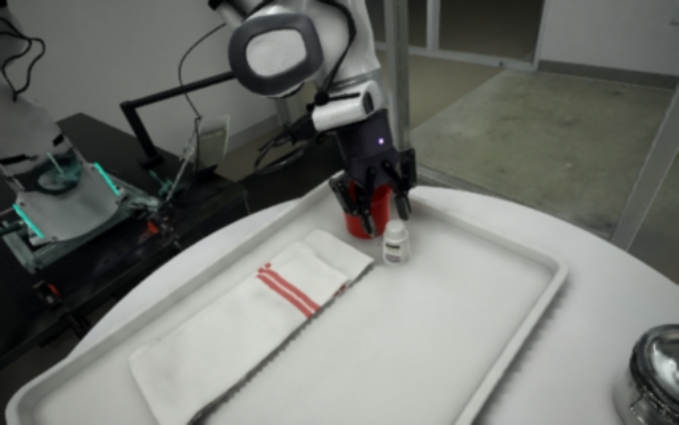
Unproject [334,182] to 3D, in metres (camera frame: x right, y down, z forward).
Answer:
(-0.006, -0.040, 0.492)

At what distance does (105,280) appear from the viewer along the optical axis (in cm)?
64.7

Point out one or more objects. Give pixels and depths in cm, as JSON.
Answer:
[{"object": "white bottle", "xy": [394, 238], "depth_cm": 55.3}]

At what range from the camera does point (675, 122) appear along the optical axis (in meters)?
1.05

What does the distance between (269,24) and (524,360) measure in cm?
49.6

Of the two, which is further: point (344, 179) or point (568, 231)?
point (568, 231)

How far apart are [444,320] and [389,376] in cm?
11.0

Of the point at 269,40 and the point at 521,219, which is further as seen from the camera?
the point at 521,219

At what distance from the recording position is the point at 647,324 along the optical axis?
1.505 feet

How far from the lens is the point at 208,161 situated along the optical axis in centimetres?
86.3

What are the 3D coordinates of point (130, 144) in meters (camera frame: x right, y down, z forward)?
(-0.625, -0.204, 1.090)

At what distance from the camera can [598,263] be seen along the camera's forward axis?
1.771 ft

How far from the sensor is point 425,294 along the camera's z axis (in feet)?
1.75

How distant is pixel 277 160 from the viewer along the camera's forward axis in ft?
7.87

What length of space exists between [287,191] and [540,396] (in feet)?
5.90

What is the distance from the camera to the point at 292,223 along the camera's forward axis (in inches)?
27.64

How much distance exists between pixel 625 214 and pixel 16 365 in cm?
235.5

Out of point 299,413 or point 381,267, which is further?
point 381,267
